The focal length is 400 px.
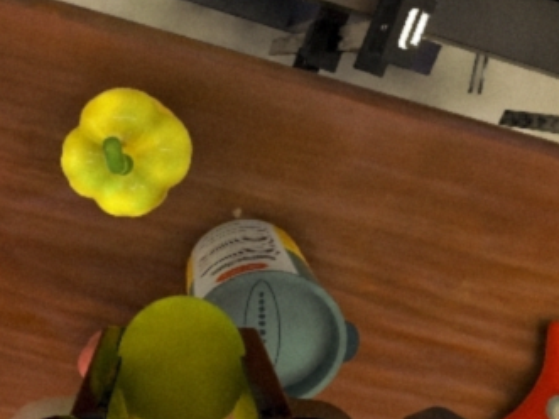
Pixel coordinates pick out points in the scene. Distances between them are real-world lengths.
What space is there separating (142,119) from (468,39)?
0.21 m

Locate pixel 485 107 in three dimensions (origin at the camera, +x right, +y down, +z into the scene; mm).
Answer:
(455, -266, 1087)

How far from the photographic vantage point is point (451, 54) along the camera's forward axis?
1.02 m

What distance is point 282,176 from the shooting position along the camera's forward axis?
21.3 cm

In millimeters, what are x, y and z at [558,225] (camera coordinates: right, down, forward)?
(136, 2, 260)

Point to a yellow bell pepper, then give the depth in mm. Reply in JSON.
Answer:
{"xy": [120, 161], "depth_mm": 120}

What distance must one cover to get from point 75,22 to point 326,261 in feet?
0.58

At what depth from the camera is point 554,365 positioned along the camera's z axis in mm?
280

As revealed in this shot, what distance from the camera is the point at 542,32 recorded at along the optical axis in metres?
0.27

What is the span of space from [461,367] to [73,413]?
0.25 meters

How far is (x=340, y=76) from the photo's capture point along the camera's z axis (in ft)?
3.19

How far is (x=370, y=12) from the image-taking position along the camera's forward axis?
23.9 cm

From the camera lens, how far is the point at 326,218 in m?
0.23

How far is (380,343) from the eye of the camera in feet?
0.87

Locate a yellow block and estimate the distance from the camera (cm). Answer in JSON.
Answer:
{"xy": [200, 350], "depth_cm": 9.6}
